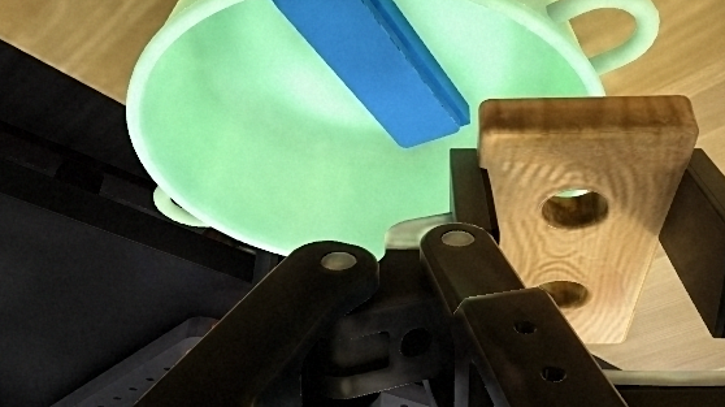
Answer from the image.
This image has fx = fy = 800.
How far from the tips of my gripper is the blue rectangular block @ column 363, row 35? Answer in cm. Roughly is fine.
12
